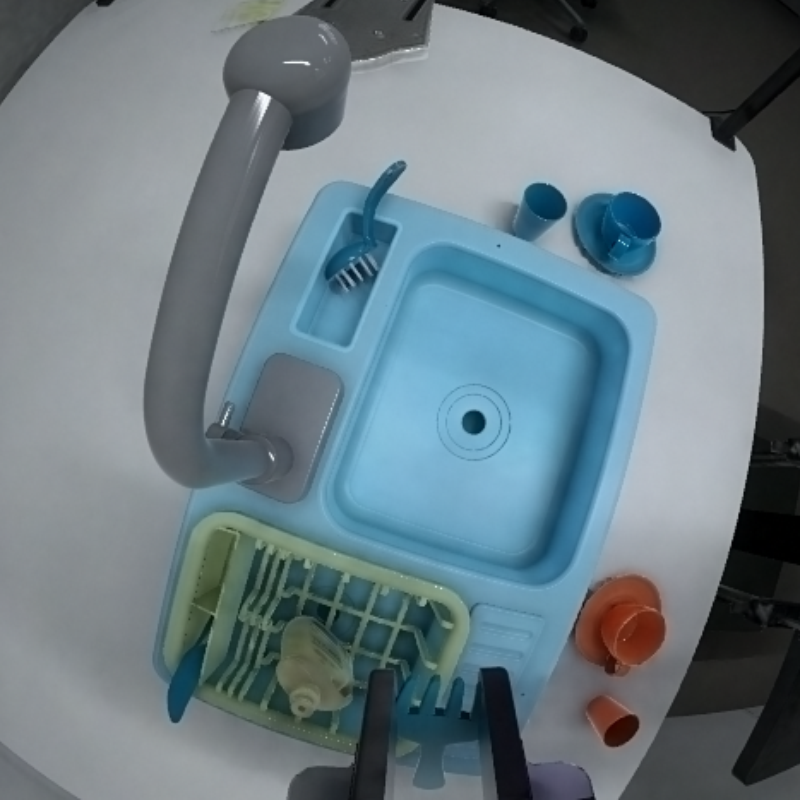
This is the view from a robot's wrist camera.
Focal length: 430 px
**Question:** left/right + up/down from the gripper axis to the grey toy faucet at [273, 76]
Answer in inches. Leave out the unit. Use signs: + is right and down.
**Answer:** -1.5, -5.7

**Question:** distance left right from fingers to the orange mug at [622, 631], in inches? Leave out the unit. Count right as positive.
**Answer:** 7.4

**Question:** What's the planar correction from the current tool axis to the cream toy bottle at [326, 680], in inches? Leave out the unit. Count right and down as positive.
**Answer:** -2.5, 5.1

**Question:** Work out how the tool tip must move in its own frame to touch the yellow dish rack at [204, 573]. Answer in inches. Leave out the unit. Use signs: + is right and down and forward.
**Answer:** -5.8, 3.2, 5.2

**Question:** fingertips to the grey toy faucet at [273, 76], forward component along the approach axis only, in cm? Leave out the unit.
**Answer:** 2.6

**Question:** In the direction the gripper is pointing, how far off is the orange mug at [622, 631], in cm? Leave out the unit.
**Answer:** 20.7

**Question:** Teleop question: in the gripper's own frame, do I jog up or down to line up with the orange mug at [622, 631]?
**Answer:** down

